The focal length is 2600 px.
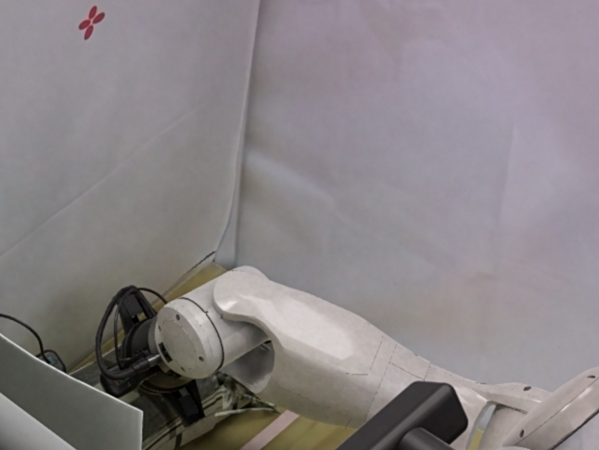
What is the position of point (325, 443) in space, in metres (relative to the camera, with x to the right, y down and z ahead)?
(0.027, 0.227, 2.696)

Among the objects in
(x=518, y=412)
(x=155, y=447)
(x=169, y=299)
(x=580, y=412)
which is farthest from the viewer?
(x=169, y=299)

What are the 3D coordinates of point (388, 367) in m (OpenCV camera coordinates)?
(0.081, 0.131, 2.378)

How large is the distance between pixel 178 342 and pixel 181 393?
26.8 centimetres

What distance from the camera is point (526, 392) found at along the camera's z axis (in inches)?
93.03

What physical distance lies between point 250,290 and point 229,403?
0.337 metres

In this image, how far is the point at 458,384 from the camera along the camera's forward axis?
2391 millimetres

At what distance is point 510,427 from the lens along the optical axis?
7.745 ft

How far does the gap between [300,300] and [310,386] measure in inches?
3.13

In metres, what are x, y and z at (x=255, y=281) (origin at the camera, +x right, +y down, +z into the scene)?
(-0.040, 0.052, 2.387)

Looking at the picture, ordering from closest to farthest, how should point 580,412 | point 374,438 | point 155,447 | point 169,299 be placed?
point 374,438 < point 580,412 < point 155,447 < point 169,299

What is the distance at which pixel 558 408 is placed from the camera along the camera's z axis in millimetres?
2062

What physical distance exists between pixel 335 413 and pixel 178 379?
0.601 feet

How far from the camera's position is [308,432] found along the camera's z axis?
270.6cm

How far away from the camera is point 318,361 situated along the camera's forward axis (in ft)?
7.746

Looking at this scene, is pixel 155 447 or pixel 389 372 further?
pixel 155 447

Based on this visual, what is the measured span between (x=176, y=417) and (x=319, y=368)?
0.324 meters

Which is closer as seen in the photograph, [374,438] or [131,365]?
[374,438]

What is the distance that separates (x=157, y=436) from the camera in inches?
103.67

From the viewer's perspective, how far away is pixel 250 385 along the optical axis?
244.3 centimetres

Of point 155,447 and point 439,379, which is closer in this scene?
point 439,379

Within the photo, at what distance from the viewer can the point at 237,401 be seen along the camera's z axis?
2.696 metres

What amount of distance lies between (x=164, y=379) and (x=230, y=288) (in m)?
0.171
